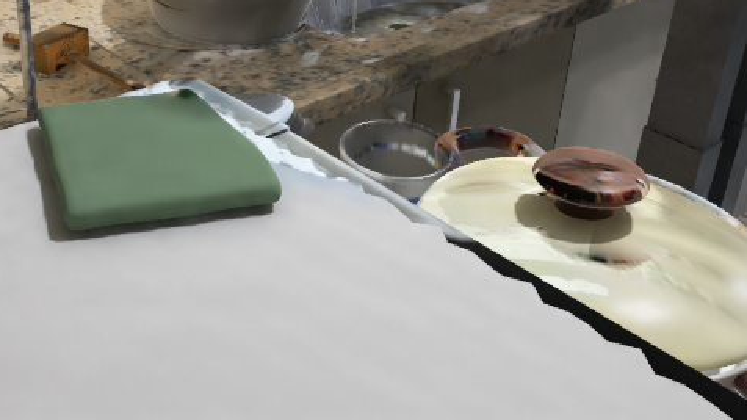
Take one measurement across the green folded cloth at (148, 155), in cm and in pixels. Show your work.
Physical span ≈ 11.0 cm
Edge pixels: (51, 169), (253, 142)
Span in pixels = √((253 − 51)² + (169 − 142)²) = 204 px
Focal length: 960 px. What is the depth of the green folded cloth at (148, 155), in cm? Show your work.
Depth = focal length × physical span ÷ span in pixels = 960 × 11.0 ÷ 204 = 51.8 cm
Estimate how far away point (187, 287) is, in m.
0.449
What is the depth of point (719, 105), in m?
1.056
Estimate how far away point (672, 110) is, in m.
1.085
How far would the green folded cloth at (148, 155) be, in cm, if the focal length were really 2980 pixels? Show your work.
Depth = focal length × physical span ÷ span in pixels = 2980 × 11.0 ÷ 204 = 160.7 cm
